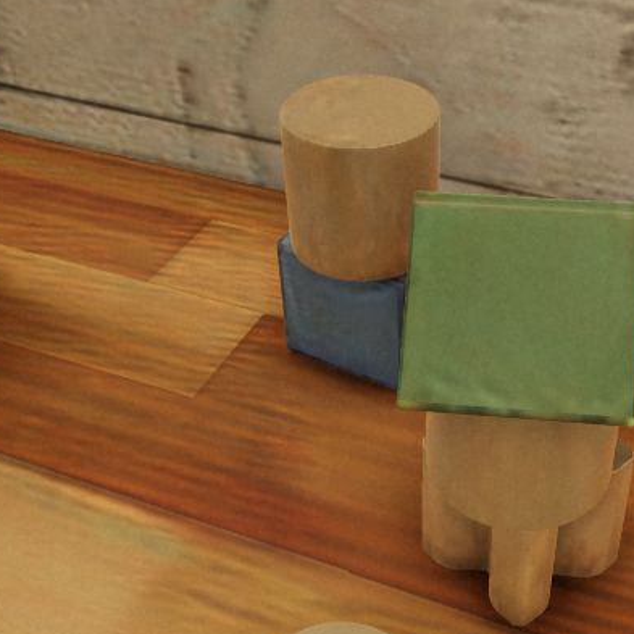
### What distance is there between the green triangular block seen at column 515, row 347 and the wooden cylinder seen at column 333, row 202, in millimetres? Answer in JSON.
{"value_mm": 67}

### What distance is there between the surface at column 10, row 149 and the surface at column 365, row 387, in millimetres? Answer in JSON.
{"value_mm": 147}

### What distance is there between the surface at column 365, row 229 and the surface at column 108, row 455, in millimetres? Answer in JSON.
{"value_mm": 67}

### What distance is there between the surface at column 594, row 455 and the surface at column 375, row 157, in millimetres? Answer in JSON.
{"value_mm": 65}

